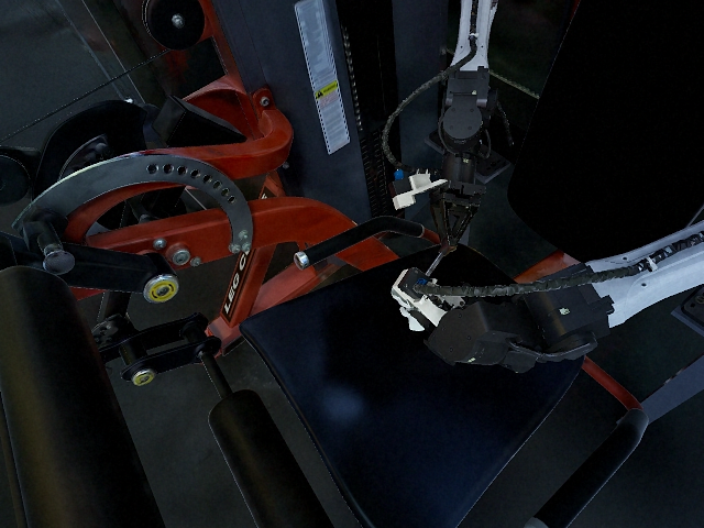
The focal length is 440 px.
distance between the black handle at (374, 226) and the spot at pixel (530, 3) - 99.9 cm.
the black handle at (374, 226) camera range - 94.9 cm.
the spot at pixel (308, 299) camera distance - 84.5 cm.
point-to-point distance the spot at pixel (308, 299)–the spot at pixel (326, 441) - 27.4 cm.
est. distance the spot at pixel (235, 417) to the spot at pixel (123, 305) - 39.7 cm.
